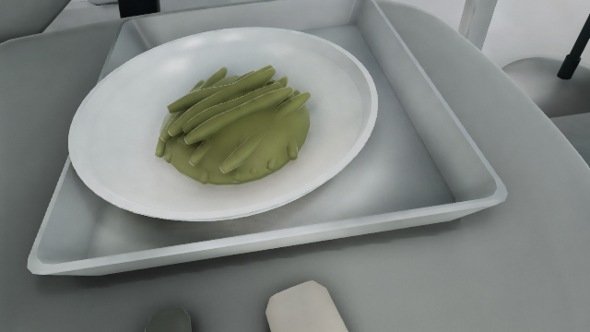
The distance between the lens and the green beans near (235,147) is 7.1 inches.
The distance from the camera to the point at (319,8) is 11.3 inches.
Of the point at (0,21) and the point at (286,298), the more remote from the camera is the point at (0,21).
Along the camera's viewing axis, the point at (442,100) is 7.4 inches out.
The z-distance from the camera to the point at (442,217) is 6.0 inches.
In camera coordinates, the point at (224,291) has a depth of 6.0 inches.
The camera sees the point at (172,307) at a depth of 5.8 inches.
